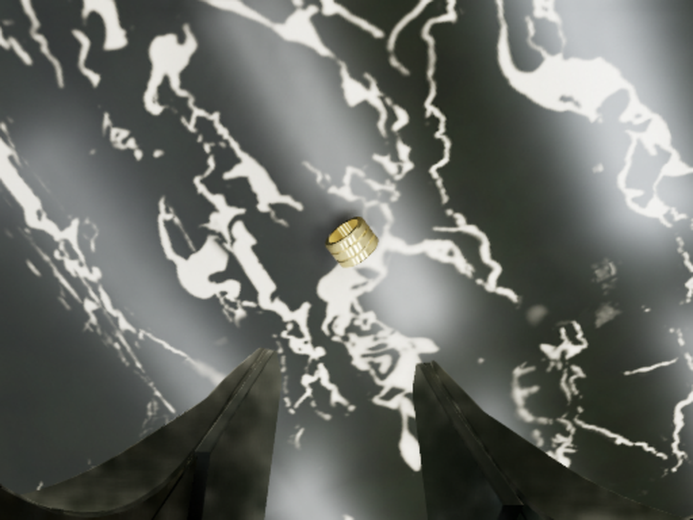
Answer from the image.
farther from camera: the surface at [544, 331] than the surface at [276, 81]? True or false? True
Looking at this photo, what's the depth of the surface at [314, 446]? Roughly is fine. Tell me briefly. The depth is 22 cm.
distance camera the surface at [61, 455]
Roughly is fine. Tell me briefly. The surface at [61, 455] sits about 23 cm away.
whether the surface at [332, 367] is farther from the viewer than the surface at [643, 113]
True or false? True
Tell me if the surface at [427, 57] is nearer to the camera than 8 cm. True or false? False
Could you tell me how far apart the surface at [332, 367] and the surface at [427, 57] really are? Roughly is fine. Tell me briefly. It comes to 10 cm.
